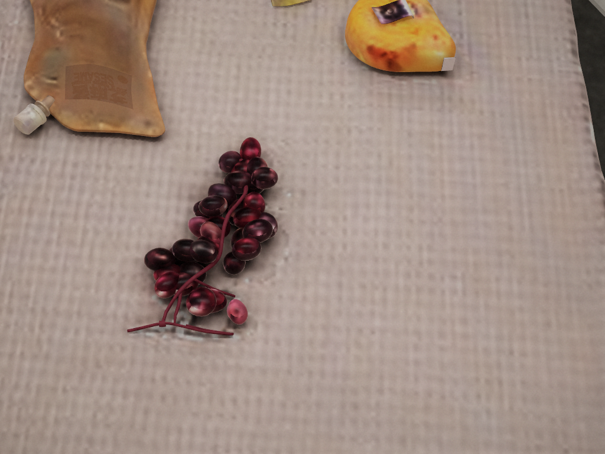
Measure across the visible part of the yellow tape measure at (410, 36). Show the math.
True size: about 8.5 cm
Endpoints: (345, 36), (450, 36)
Size in pixels = 450 - 345 = 105 px
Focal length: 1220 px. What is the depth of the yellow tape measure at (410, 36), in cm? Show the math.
Distance = focal length * true size / size in pixels = 1220 * 8.5 / 105 = 98.8 cm
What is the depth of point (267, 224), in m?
0.878
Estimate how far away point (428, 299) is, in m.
0.886
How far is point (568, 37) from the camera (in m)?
1.034
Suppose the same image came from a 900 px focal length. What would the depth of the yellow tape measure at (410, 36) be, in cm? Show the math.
Distance = focal length * true size / size in pixels = 900 * 8.5 / 105 = 72.9 cm
